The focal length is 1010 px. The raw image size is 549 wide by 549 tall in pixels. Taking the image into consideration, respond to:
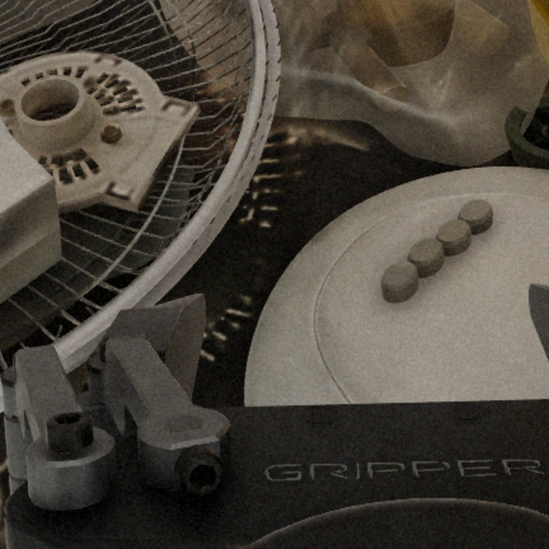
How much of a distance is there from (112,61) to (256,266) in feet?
0.430

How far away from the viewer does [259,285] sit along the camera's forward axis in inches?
18.93

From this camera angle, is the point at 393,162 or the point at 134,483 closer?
the point at 134,483

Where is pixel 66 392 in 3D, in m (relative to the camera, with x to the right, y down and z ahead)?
(-0.027, 0.015, 0.136)

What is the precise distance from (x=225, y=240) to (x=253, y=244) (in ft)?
0.046

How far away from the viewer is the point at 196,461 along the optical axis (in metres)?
0.118

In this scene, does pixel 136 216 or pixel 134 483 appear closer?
pixel 134 483

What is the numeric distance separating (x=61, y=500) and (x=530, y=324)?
0.308 m

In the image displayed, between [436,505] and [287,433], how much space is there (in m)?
0.046

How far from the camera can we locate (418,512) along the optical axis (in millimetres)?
90

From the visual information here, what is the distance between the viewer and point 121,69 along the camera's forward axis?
1.671 ft

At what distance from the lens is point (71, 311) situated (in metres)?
0.478

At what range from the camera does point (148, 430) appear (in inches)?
4.88

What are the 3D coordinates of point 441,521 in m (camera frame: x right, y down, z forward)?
(0.014, 0.020, 0.089)

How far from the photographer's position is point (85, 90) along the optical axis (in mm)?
502

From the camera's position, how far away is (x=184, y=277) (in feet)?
1.597
